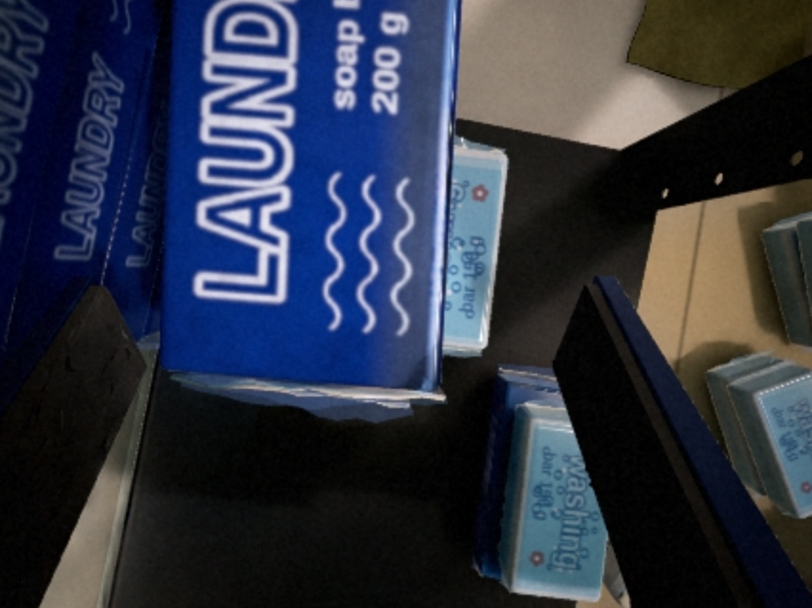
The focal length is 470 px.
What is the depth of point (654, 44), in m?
0.386
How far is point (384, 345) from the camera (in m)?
0.101
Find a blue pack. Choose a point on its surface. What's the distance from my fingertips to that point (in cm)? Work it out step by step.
Where the fingertips would meet: at (347, 328), depth ≈ 9.5 cm
Blue pack: at (258, 54), depth ≈ 9.9 cm
Forward = object depth - fingertip depth = 9.9 - 9.5 = 0.4 cm
Right of the fingertips ≈ -1.9 cm
Down from the fingertips ≈ -5.7 cm
Total distance = √(forward² + right² + down²) = √(0.4² + (-1.9)² + (-5.7)²) = 6.0 cm
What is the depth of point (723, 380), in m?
0.364
